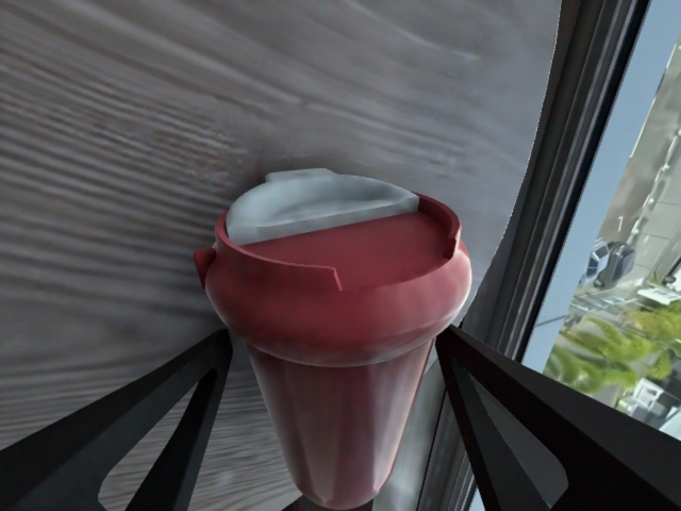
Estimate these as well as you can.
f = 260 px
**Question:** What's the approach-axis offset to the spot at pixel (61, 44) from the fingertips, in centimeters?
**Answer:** That'd be 2.2 centimeters.

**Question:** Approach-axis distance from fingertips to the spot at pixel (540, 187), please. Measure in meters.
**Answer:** Estimated 0.178 meters.

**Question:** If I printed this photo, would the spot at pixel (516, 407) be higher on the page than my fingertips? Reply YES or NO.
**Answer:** NO.

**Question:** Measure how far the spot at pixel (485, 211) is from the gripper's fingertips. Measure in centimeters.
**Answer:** It measures 13.3 centimeters.

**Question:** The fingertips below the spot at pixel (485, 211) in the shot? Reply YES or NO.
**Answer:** YES.

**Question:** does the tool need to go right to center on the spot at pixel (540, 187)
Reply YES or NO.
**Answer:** YES

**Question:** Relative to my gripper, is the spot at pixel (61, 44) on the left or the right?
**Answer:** left

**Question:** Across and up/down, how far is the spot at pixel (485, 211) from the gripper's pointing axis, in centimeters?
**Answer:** Shift 10.1 centimeters right and 2.9 centimeters up.

